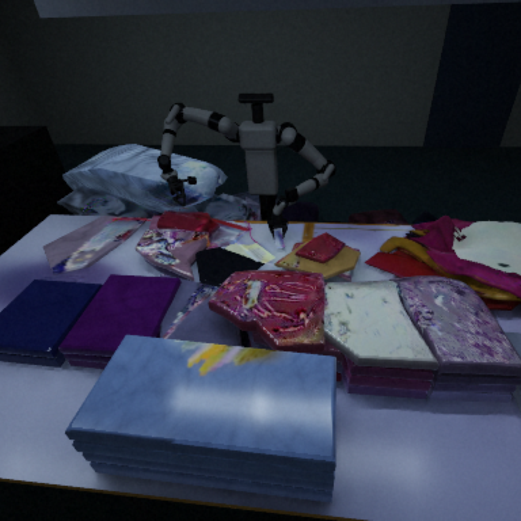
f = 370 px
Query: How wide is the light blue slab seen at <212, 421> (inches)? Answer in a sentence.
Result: The width across the light blue slab seen at <212, 421> works out to 12.3 in.
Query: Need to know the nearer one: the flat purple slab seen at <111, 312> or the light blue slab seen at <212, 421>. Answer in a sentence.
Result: Comparing the flat purple slab seen at <111, 312> and the light blue slab seen at <212, 421>, the smaller distance from the camera belongs to the light blue slab.
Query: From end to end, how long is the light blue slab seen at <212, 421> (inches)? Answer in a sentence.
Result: End to end, the light blue slab seen at <212, 421> spans about 26.0 in.
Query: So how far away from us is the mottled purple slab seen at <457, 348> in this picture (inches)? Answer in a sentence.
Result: Looking through the camera, the mottled purple slab seen at <457, 348> is about 44.1 in away.
